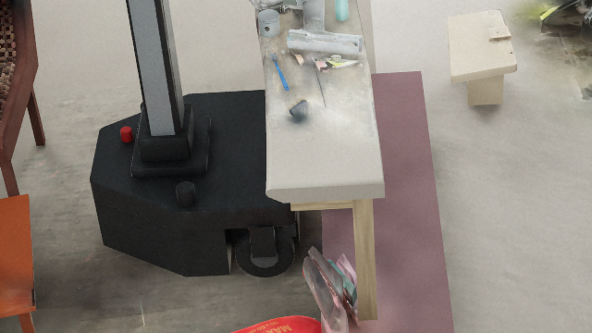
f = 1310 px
Please report the distance between the lens and the grey motorcycle piston near (270, 18). In feet, please. Use a full sentence.
=> Measured from the camera, the grey motorcycle piston near (270, 18) is 11.8 feet away.
Can you see whether the grey metal machine housing near (314, 17) or point (481, 50) is farther from the camera? Use a full sentence.
=> Of the two, the grey metal machine housing near (314, 17) and point (481, 50), the farther is point (481, 50).
So how far away from us is the reddish-brown chair near (23, 38) in this picture? In feet, please. Use a full sentence.
=> In camera coordinates, the reddish-brown chair near (23, 38) has a depth of 13.7 feet.
how far away is point (288, 116) from the camera in this shot
In feet, please. Use a full sentence.
=> The distance between the lens and point (288, 116) is 11.0 feet.
